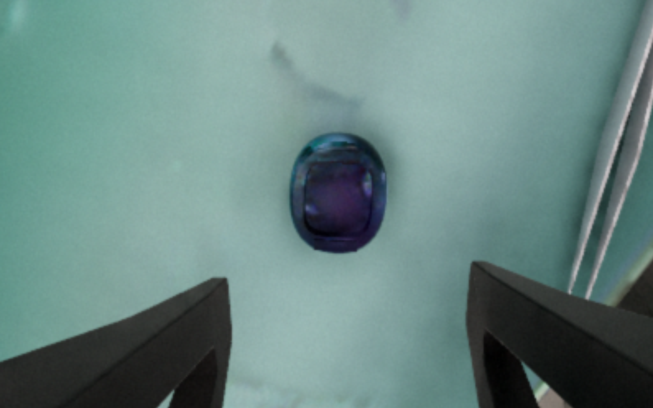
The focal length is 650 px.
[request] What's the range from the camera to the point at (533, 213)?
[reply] ~0.168 m.
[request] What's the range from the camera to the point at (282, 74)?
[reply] ~0.154 m.
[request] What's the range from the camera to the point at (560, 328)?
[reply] ~0.076 m.
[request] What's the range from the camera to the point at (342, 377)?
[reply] ~0.194 m.
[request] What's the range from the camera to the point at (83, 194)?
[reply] ~0.170 m.
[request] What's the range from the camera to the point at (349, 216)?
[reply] ~0.163 m.
